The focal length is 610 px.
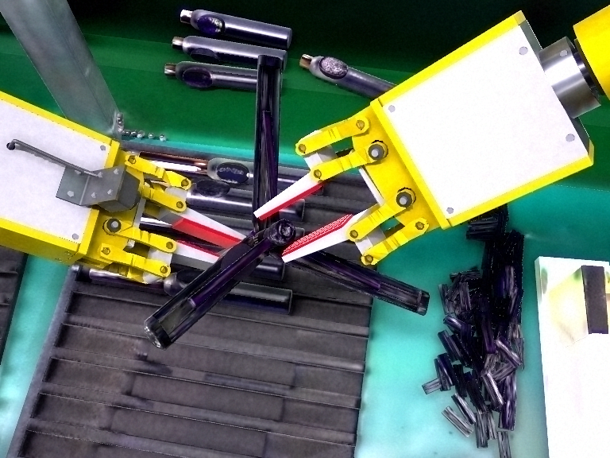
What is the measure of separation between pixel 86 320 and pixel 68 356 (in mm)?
40

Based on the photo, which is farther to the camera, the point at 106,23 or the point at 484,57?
the point at 106,23

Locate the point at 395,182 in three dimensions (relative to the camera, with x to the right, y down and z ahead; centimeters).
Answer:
(5.8, -3.0, 38.7)

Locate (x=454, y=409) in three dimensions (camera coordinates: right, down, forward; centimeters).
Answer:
(15.5, 18.7, 62.8)

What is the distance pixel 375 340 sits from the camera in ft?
2.152

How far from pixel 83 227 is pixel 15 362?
30.3cm

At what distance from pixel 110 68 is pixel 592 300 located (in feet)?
2.086

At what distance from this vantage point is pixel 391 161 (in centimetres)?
38.3

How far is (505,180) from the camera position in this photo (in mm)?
350

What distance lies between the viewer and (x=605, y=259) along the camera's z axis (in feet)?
2.283

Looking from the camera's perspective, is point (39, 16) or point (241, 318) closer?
point (39, 16)

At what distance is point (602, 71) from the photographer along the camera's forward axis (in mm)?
307

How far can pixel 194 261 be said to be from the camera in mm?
484

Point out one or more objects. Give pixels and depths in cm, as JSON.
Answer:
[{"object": "loose black clip", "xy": [511, 311], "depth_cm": 65.1}]

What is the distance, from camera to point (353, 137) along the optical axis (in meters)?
0.388

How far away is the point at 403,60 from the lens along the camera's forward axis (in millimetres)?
810

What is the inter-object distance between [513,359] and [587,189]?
0.796 feet

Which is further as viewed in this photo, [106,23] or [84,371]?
[106,23]
